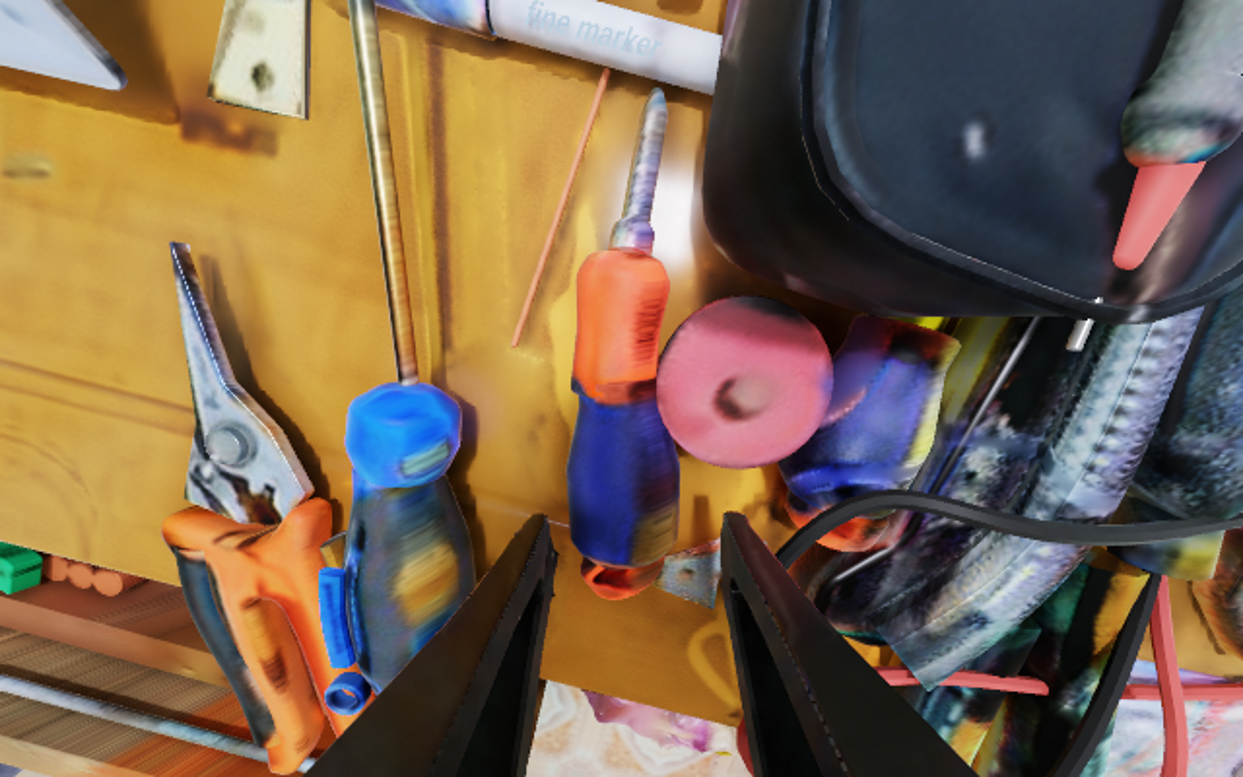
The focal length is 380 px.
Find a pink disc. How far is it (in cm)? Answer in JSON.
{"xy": [766, 371], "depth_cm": 9.4}
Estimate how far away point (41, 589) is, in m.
0.257
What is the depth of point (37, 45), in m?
0.094
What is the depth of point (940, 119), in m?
0.052
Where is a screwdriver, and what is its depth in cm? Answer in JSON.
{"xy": [616, 500], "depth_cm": 9.5}
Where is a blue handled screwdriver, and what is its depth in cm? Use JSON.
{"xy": [422, 540], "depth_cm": 10.2}
